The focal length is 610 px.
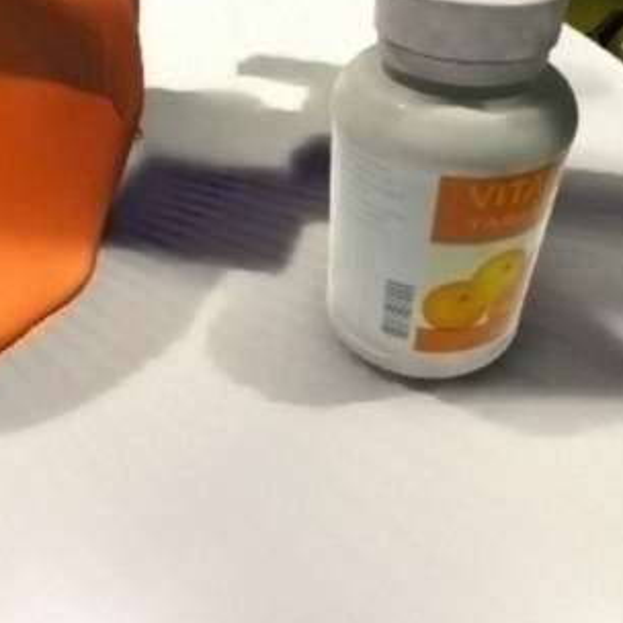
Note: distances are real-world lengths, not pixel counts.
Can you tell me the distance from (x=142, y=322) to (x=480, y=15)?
124 millimetres

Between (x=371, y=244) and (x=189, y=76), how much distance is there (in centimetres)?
21.5

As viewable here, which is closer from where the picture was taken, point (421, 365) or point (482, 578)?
point (482, 578)

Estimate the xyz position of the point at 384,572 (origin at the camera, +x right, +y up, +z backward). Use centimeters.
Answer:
(1.6, -5.3, -12.9)

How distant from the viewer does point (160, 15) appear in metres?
0.380

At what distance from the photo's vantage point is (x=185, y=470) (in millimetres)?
147

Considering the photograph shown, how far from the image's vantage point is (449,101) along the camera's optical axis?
11.8 cm

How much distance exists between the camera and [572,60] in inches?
13.09

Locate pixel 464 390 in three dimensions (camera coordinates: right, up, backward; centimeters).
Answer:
(4.2, -2.0, -16.3)

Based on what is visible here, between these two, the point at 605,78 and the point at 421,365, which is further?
the point at 605,78

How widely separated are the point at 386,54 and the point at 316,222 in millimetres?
99

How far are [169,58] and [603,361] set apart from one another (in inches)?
10.75

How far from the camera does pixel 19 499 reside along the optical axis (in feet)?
0.467

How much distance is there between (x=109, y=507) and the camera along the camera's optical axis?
14.1 cm

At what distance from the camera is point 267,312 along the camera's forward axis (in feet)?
0.606

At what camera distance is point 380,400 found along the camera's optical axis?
0.161 m
